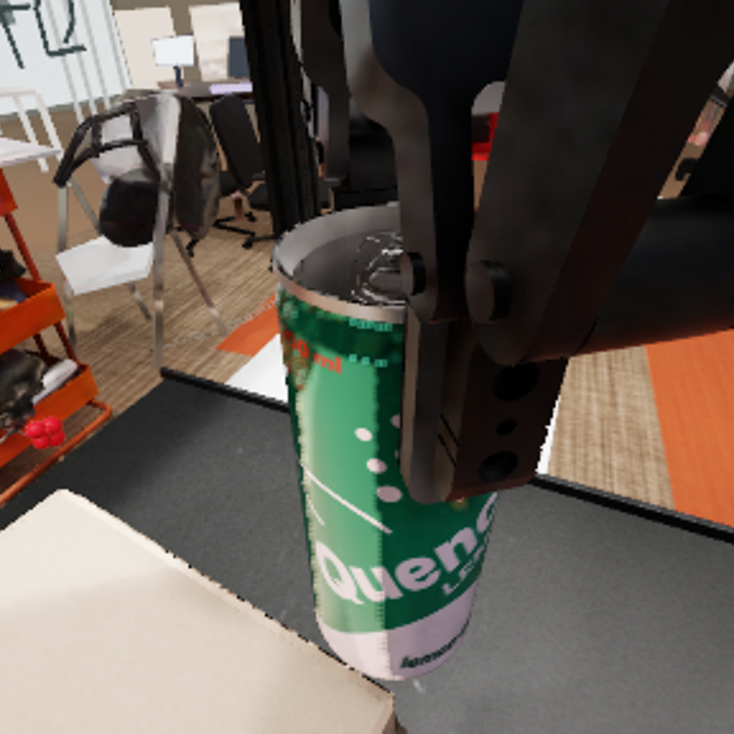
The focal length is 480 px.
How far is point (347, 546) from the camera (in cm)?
10.8
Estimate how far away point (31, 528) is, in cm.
22.0
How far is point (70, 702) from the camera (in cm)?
16.0
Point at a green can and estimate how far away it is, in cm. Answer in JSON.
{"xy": [347, 319], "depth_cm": 7.5}
